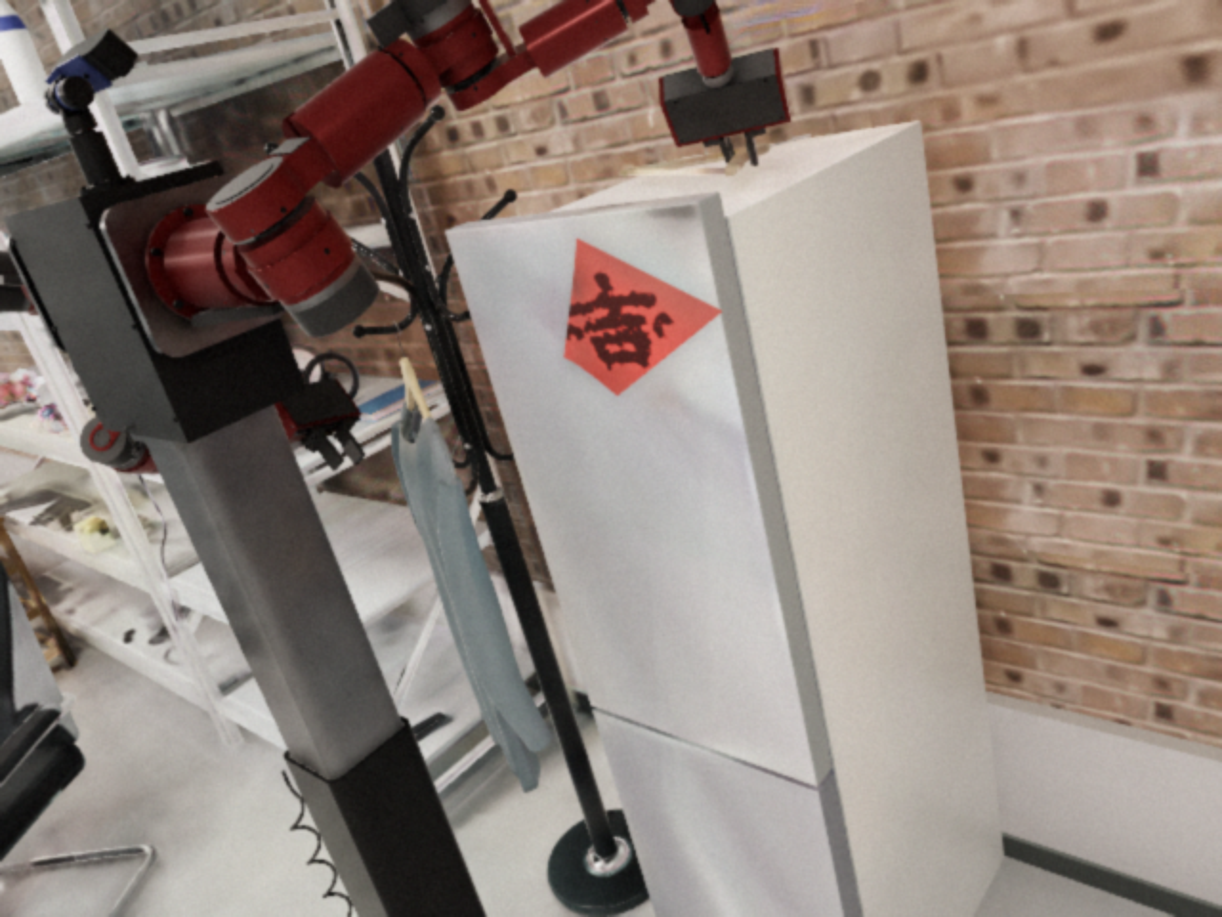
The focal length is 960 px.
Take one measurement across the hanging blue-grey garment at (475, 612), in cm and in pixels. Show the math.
Real size ~ 79.0 cm
Edge pixels: (402, 404), (537, 786)
Apparent size = sqrt((537 - 402)**2 + (786 - 404)**2) = 405 px
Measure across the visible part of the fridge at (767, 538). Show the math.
Real size ~ 71.8 cm
Edge pixels: (548, 563), (965, 516)
Apparent size = sqrt((965 - 548)**2 + (563 - 516)**2) = 420 px
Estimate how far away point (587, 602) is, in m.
1.540
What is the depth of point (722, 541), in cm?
127.1
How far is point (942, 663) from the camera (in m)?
1.659
